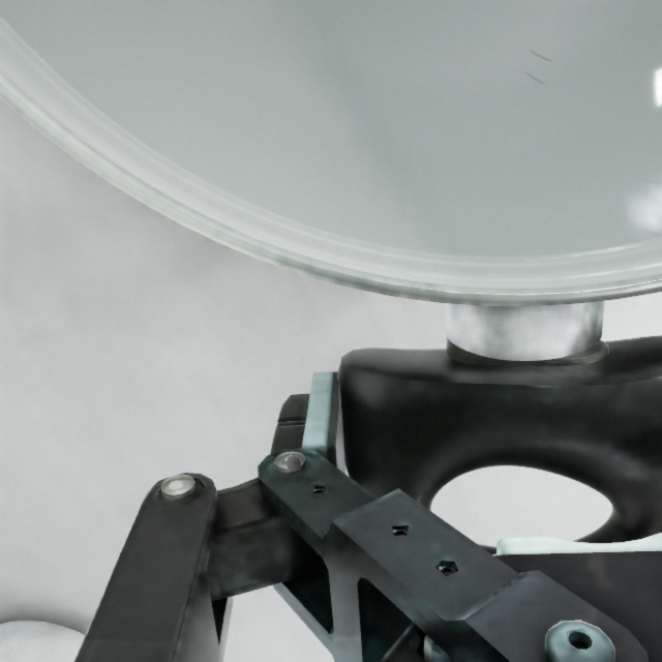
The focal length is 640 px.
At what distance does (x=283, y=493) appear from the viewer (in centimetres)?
10.3

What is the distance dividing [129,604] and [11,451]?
0.689 ft

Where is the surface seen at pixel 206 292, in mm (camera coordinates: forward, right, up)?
(236, -46, 14)

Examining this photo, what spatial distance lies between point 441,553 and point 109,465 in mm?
214

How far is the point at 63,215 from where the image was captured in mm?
227

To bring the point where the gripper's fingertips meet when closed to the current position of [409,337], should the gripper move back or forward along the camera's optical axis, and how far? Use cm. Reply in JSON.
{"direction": "forward", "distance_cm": 7.7}

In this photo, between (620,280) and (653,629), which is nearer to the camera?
(653,629)

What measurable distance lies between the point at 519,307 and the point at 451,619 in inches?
2.96

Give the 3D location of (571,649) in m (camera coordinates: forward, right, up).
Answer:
(0.062, 0.023, -0.030)

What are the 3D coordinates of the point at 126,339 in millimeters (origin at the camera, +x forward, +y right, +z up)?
(244, -78, -3)

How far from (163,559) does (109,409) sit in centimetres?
17.7

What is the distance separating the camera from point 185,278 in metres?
0.235

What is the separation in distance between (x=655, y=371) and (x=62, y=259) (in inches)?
7.70

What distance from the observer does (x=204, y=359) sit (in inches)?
9.70

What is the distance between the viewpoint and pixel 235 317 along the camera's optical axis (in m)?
0.240

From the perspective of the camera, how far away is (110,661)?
7.5 centimetres

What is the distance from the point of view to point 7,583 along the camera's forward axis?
29.0 cm

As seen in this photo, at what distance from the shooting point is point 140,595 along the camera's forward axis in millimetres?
84

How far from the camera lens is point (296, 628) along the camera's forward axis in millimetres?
296

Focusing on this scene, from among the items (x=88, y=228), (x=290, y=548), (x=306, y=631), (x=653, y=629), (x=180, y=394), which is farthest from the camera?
(x=306, y=631)

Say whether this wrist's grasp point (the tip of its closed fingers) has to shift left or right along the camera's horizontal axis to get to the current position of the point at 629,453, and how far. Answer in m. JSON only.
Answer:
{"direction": "right", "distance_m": 0.019}

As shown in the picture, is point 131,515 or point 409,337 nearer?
point 409,337

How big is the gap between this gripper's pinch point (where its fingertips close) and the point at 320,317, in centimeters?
9.0

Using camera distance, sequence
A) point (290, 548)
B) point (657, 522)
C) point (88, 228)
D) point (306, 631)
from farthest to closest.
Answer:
1. point (306, 631)
2. point (88, 228)
3. point (657, 522)
4. point (290, 548)

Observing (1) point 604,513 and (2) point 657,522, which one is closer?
(2) point 657,522

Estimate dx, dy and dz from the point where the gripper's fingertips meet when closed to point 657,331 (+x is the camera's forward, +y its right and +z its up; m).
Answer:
(0.074, 0.078, 0.012)

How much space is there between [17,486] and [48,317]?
0.264 ft
